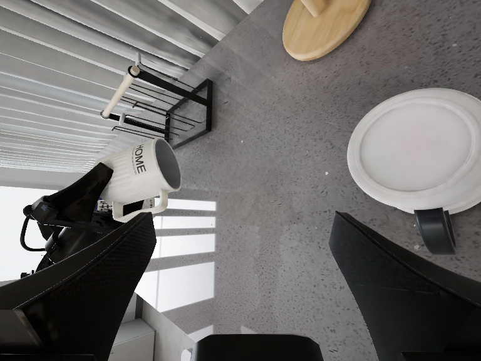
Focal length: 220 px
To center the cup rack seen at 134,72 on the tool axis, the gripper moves 18.5 centimeters to the left and 8.3 centimeters up.
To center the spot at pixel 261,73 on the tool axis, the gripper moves 3.8 centimeters to the right and 8.2 centimeters up.
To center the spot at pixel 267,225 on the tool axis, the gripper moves 4.1 centimeters to the right and 13.6 centimeters down.
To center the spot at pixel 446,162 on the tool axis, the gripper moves 13.0 centimeters to the right and 2.6 centimeters up.
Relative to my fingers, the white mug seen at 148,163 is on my left.
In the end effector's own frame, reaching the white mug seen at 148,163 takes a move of 12.0 centimeters to the left, 2.6 centimeters down and 16.3 centimeters forward.
